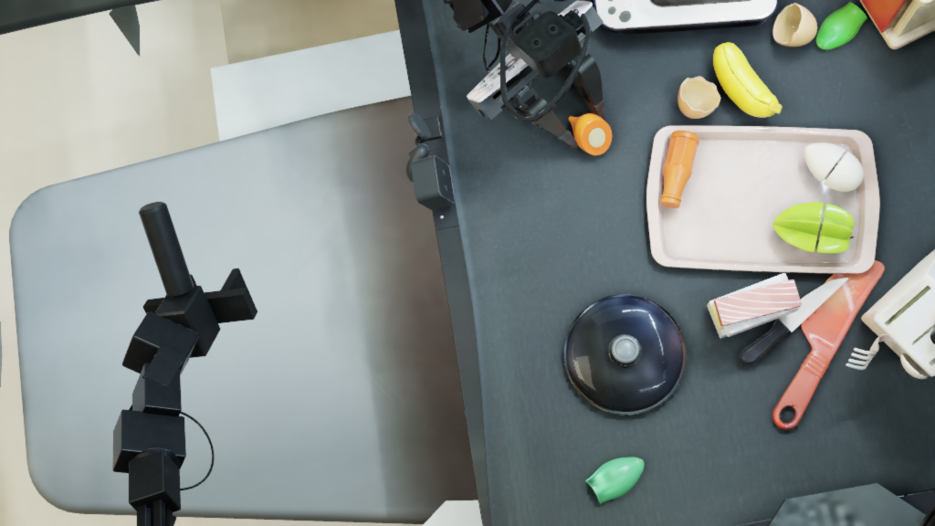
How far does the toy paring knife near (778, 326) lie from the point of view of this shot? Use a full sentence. From the lens, the toy paring knife near (778, 326) is about 1.078 metres away.
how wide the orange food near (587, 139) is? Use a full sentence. For the orange food near (587, 139), the width is 0.038 metres.
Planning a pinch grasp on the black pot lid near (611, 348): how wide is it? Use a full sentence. The black pot lid near (611, 348) is roughly 0.120 metres across.
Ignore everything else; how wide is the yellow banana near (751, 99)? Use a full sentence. The yellow banana near (751, 99) measures 0.034 metres across.
